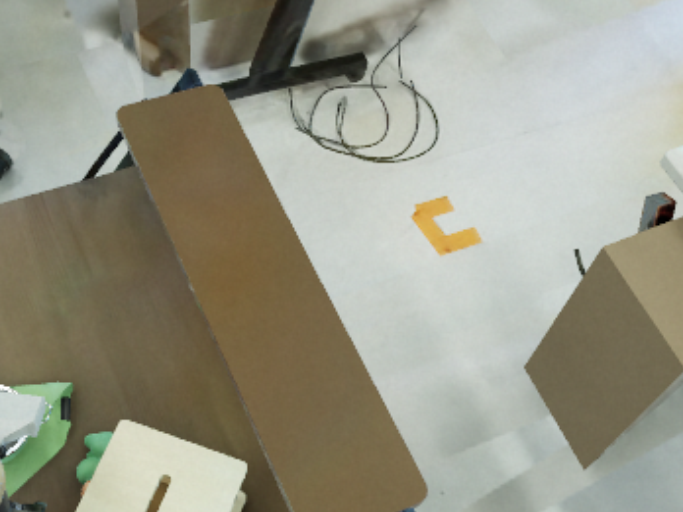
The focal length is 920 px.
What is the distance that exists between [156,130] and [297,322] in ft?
1.086

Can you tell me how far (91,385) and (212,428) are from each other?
16.2 centimetres

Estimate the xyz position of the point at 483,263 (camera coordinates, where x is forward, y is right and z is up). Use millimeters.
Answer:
(2162, 330, -21)

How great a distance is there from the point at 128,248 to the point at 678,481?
4.224 feet

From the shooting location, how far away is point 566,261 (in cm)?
219.1

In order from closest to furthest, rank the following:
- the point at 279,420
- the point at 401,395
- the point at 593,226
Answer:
1. the point at 279,420
2. the point at 401,395
3. the point at 593,226

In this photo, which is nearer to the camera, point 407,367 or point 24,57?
point 407,367

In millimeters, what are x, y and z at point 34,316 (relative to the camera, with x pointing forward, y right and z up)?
(1176, -396, -79)

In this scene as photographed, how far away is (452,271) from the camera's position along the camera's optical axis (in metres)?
2.140

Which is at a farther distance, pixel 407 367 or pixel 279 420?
pixel 407 367

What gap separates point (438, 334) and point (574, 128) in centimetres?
73.1

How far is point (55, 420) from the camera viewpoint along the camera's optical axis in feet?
3.601

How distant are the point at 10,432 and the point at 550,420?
1.355 m

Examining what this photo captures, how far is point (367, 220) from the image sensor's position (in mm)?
2193

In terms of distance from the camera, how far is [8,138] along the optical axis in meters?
2.210

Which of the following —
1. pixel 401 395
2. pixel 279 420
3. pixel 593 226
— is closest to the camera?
pixel 279 420

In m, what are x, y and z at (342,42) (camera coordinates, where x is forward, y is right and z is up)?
(2.500, 0.001, 0.561)

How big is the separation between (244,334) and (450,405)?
0.987 m

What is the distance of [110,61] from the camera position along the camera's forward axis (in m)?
2.375

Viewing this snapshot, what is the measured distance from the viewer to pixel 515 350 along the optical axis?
2.045 meters

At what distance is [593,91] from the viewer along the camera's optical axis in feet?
8.205

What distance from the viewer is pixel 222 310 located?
107.0 cm

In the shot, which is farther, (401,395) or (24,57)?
(24,57)
